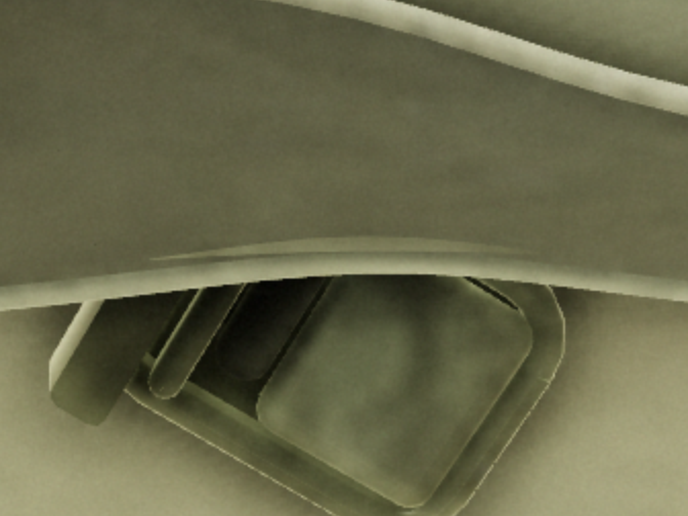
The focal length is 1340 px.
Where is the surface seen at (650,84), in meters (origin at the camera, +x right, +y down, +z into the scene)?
(0.027, -0.015, 0.121)

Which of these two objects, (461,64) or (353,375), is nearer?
(461,64)

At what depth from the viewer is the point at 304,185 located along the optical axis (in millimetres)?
134

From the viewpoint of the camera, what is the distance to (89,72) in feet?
0.39

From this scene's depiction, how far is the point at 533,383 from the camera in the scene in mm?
162

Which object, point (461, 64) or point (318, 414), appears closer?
point (461, 64)

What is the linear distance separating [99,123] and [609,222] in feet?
0.17

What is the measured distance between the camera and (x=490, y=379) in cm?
16.1

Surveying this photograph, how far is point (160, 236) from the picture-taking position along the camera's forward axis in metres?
0.14

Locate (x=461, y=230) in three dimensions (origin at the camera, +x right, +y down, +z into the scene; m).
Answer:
(0.012, -0.003, 0.142)

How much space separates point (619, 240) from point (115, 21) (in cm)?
5.8

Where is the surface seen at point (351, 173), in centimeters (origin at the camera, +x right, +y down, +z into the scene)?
(0.1, -0.8, 13.2)

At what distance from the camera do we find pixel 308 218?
5.50 inches

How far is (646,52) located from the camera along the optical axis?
0.438 feet

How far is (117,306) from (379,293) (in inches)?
1.22

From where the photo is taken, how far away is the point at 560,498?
18.0 centimetres

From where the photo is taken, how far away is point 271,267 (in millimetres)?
145

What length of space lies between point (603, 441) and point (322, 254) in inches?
2.19

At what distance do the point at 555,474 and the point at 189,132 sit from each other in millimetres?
80
